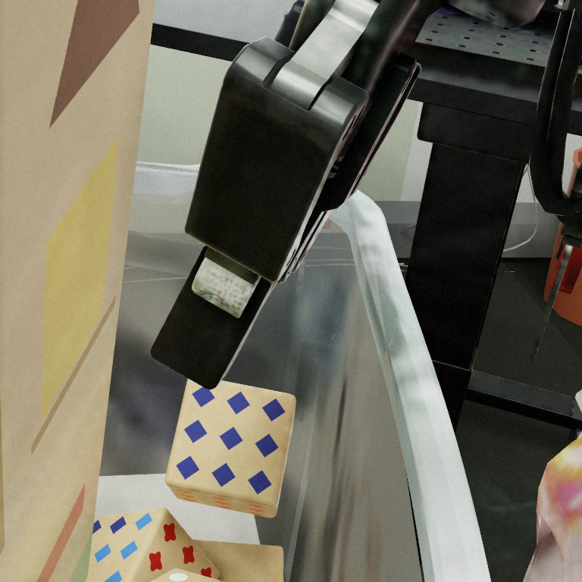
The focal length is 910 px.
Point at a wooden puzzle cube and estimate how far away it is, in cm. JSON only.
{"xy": [253, 435], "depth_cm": 44.0}
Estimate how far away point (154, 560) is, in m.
0.446
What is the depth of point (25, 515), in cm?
21.3
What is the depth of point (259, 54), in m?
0.187
